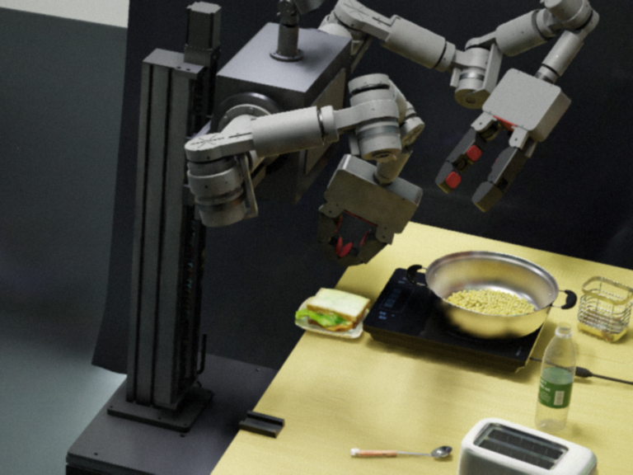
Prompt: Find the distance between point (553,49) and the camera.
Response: 4.32 metres

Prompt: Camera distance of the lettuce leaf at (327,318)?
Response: 4.17 metres

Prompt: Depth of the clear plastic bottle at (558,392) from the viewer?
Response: 3.86 metres

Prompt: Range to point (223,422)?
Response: 4.44 metres

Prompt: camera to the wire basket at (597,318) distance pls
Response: 4.31 metres

